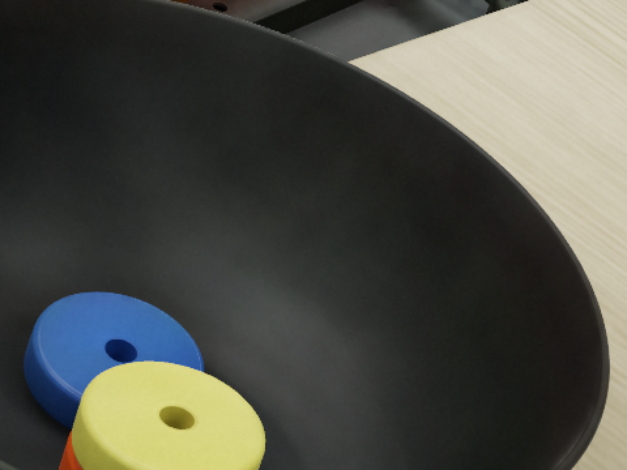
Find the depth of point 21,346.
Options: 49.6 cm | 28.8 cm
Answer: 49.6 cm
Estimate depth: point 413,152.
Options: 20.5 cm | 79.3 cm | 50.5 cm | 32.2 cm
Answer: 50.5 cm
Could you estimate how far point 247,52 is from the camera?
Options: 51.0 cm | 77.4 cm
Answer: 51.0 cm
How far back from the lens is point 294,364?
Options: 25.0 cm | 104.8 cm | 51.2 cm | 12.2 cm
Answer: 51.2 cm
